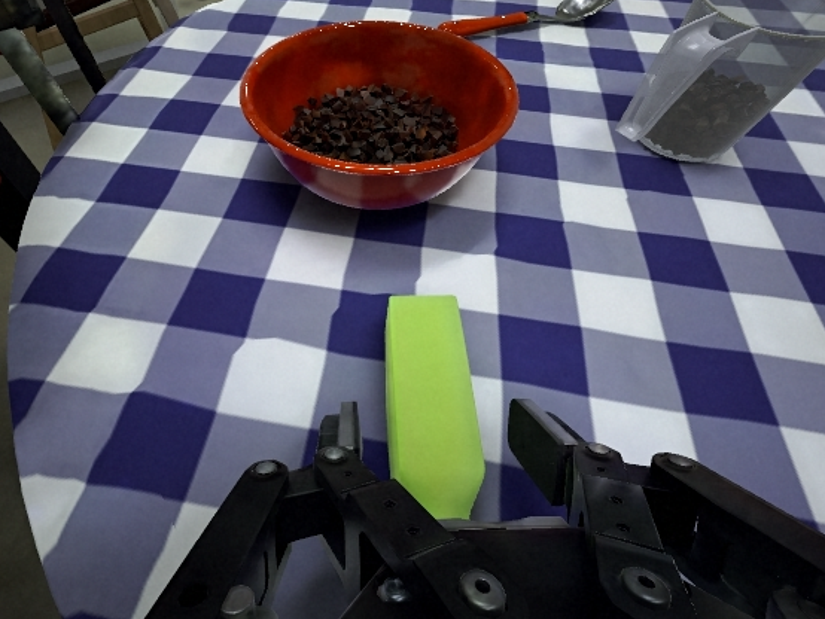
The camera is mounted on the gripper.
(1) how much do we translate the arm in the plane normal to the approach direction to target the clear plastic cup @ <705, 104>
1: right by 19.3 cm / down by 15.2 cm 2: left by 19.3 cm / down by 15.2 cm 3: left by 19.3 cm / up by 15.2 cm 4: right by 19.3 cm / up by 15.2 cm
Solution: 4
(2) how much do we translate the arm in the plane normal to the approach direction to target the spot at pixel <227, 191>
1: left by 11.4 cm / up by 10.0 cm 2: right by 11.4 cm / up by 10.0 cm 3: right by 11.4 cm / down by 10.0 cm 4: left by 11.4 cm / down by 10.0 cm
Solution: 1
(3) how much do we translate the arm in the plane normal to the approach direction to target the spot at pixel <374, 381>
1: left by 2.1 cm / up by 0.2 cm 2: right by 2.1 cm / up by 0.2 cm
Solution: 1
